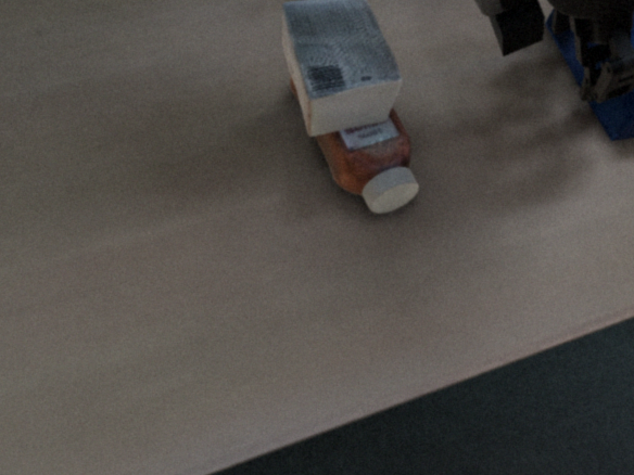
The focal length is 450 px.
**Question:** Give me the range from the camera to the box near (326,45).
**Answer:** ~32.6cm

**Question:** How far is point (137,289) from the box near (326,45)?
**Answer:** ~22.7cm

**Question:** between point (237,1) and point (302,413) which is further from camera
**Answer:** point (237,1)

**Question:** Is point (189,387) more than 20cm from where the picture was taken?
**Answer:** yes

